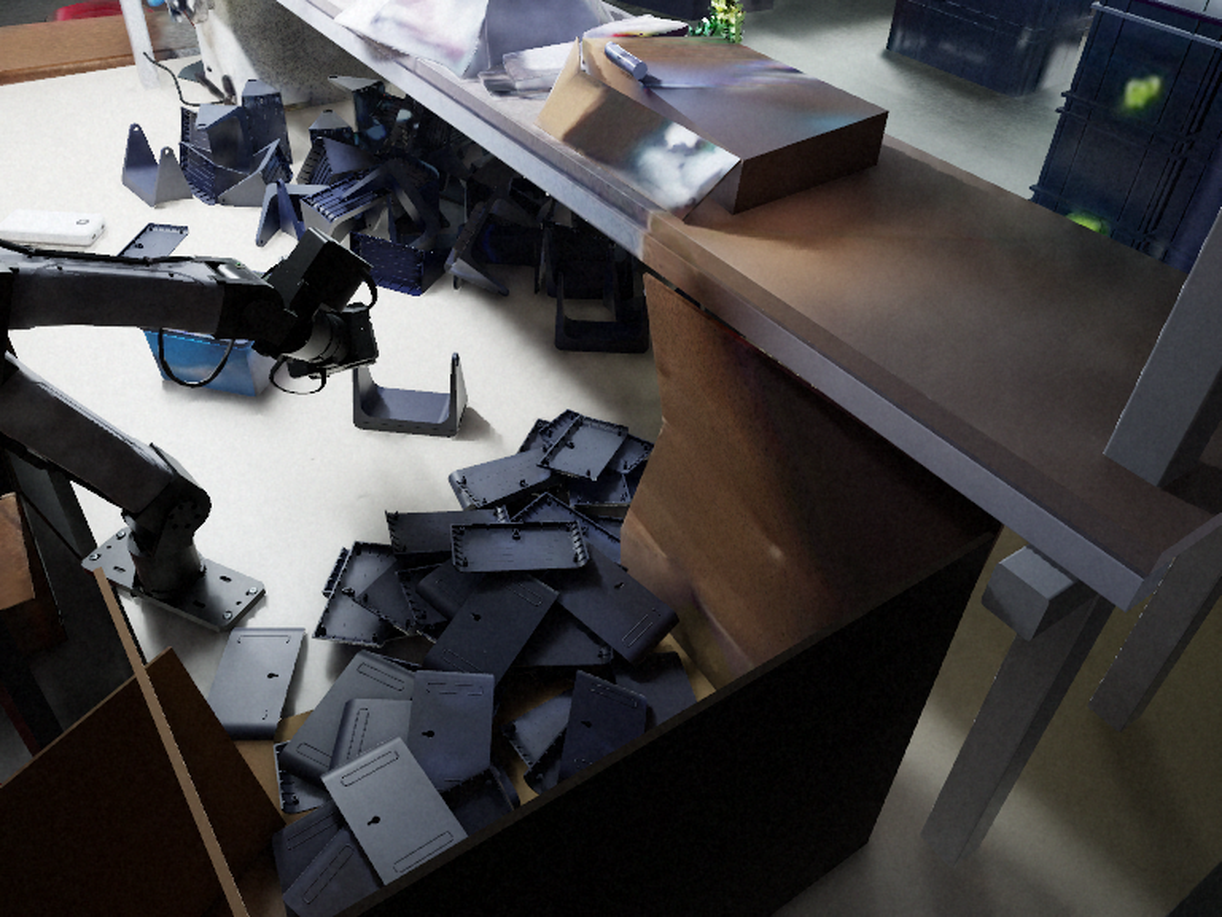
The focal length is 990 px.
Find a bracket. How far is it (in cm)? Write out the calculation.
Location: (438, 414)
Endpoints: (352, 391), (466, 391)
Span in pixels = 466 - 352 = 114 px
True span ≈ 14.5 cm
Depth = focal length × true span / span in pixels = 990 × 14.5 / 114 = 125.9 cm
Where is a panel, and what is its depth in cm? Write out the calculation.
Location: (502, 602)
Endpoints: (460, 609), (520, 651)
Span in pixels = √((520 - 460)² + (651 - 609)²) = 73 px
True span ≈ 7.3 cm
Depth = focal length × true span / span in pixels = 990 × 7.3 / 73 = 99.0 cm
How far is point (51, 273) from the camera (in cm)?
79.9
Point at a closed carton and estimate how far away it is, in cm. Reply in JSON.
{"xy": [758, 105], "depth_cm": 87.4}
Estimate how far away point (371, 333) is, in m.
1.096
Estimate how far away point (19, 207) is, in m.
1.702
